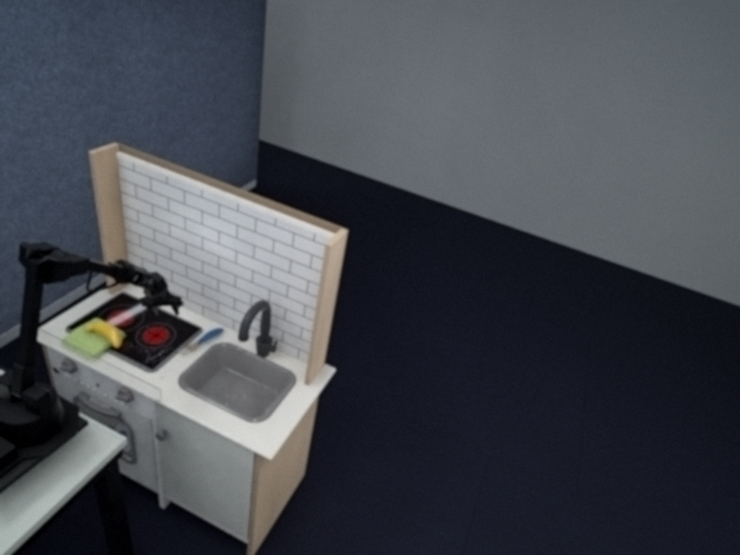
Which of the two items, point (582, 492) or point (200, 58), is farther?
point (200, 58)

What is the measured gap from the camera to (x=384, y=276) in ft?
8.91

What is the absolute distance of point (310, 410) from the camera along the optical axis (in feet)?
4.65

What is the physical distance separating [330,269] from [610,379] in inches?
70.36

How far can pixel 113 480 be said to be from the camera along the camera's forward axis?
113.1 centimetres

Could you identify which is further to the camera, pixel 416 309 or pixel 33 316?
pixel 416 309

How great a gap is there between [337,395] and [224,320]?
714mm

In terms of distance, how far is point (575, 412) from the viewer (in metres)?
2.15

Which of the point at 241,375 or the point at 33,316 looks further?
the point at 241,375

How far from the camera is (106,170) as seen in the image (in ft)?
4.17

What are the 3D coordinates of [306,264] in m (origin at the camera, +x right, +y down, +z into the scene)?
(-0.150, -0.030, 1.214)

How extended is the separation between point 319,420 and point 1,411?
1.09 metres

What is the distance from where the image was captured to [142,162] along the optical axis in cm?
126.2

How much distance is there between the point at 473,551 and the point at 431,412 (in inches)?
21.00

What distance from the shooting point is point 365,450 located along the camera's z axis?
1806mm

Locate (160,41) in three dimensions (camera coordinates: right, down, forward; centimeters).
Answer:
(-86.1, -97.1, 210.3)

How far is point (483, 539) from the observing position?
161.5 cm
